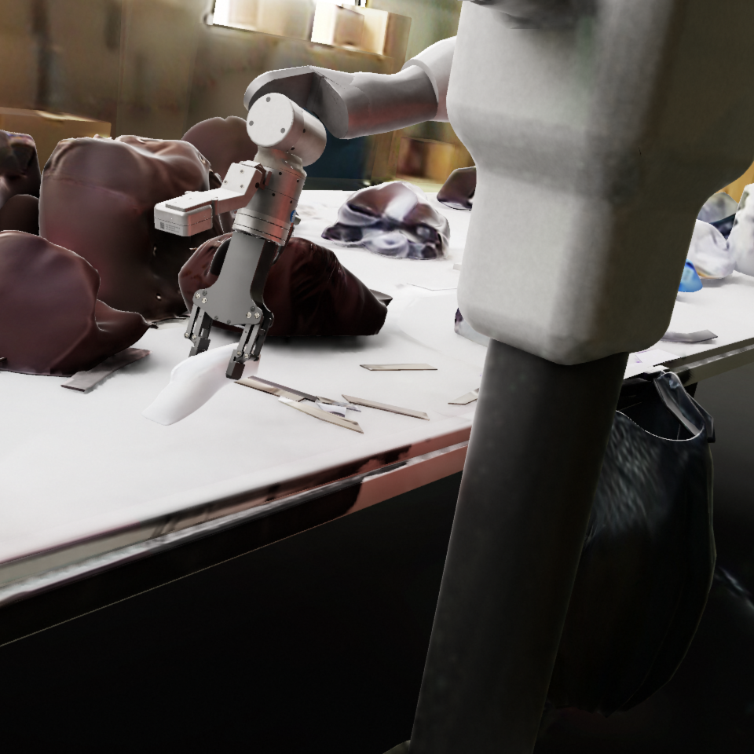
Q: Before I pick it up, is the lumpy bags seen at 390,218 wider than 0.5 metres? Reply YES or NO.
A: NO
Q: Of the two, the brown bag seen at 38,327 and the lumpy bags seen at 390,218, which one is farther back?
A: The lumpy bags is further away.
